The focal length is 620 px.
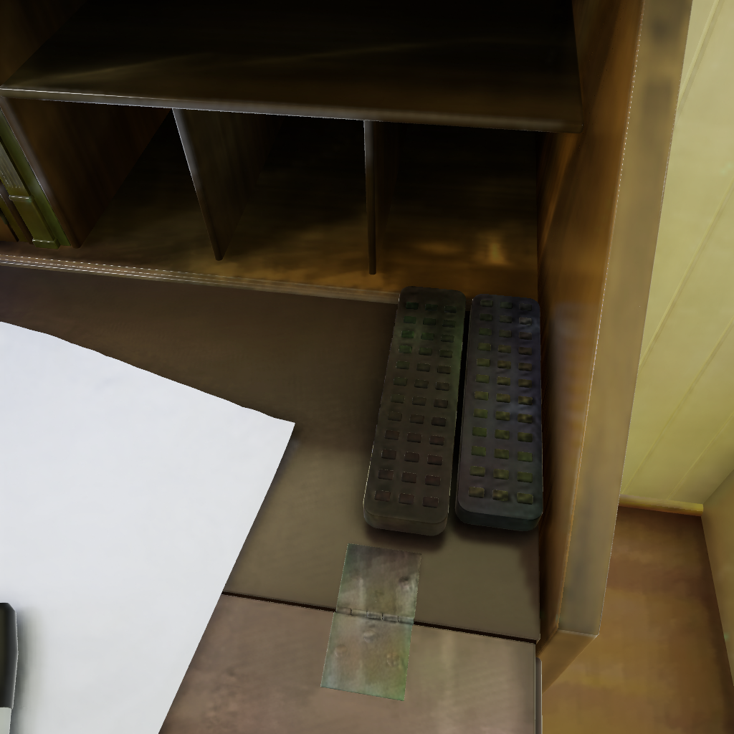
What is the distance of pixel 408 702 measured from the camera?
0.972 ft

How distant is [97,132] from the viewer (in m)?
0.502

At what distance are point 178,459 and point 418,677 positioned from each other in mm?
183

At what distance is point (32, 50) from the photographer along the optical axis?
0.417m

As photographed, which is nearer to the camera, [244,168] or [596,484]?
[596,484]

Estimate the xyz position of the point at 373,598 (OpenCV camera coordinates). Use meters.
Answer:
(0.003, 0.120, 0.324)

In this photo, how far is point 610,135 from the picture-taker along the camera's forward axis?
0.294m

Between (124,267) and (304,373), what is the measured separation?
17.7cm

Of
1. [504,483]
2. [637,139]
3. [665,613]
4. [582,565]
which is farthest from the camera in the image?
[665,613]

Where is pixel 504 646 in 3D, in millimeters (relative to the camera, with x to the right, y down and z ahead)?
(68, 138, 309)

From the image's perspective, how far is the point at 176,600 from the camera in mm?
325

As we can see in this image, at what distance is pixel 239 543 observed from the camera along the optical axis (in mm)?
342

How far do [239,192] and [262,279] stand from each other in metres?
0.087

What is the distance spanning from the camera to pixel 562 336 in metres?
0.361

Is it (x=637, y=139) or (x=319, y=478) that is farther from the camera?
(x=319, y=478)

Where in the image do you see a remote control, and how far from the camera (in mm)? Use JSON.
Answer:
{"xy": [416, 371], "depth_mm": 390}

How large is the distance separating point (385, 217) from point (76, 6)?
0.273 m

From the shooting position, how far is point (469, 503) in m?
0.335
